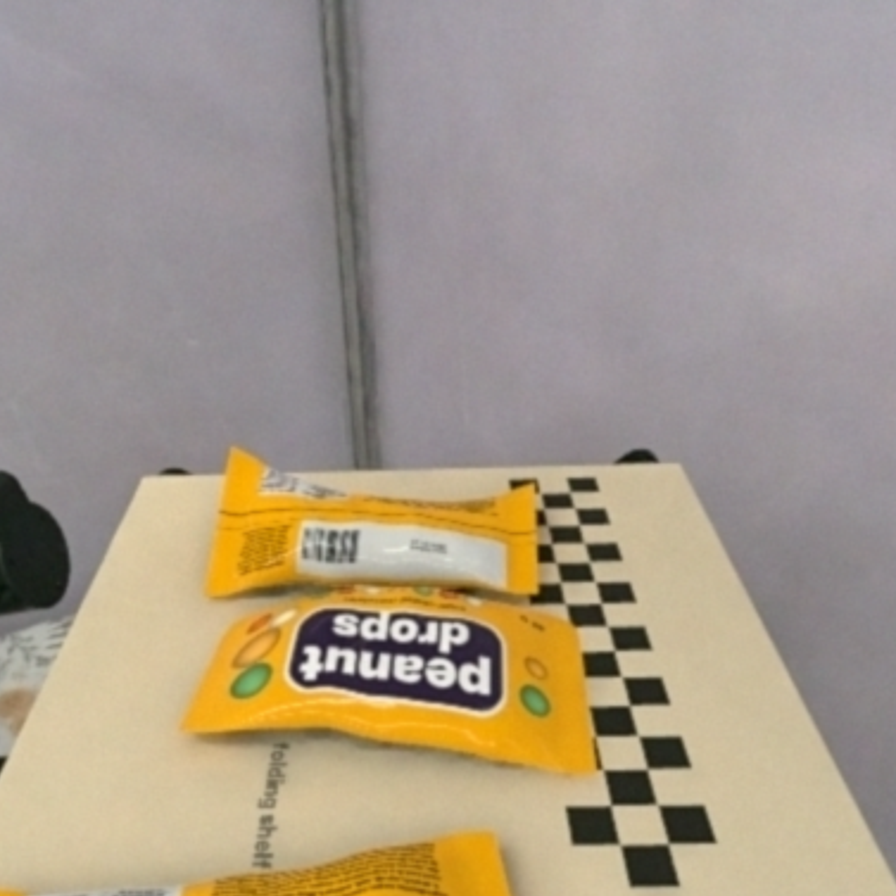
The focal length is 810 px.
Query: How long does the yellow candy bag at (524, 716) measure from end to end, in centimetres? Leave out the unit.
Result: 12.4
